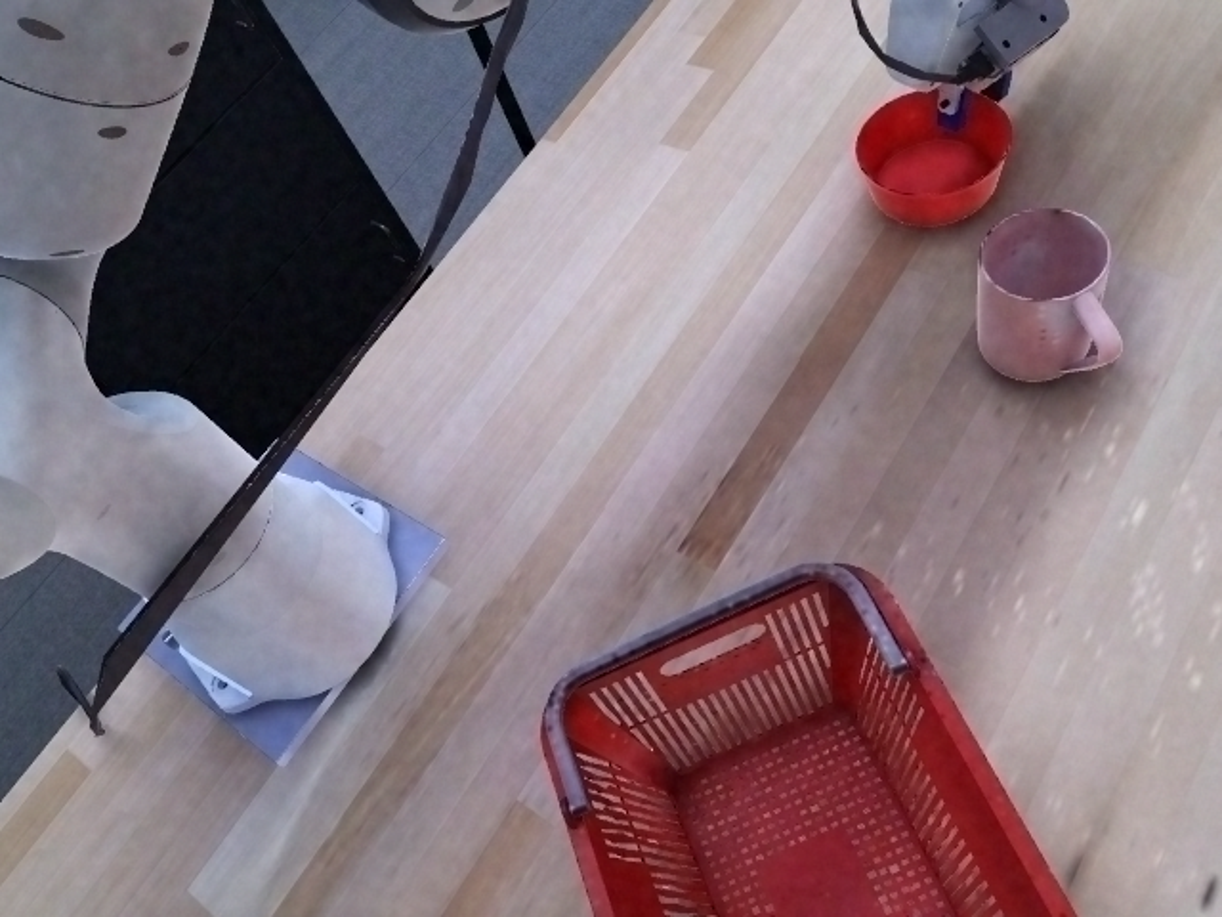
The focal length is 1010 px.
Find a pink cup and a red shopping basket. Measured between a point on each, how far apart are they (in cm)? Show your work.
Pink cup: pixel (1022, 266), depth ≈ 71.8 cm
Red shopping basket: pixel (1012, 860), depth ≈ 45.6 cm
Offset across the image ≈ 33.6 cm
Depth offset = 71.8 − 45.6 = 26.2 cm
Total distance = √(offset across the image² + depth offset²) = √(33.6² + 26.2²) = 42.6 cm
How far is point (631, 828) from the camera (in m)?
0.555
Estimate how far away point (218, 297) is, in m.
1.033
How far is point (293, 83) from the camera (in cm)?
100.6
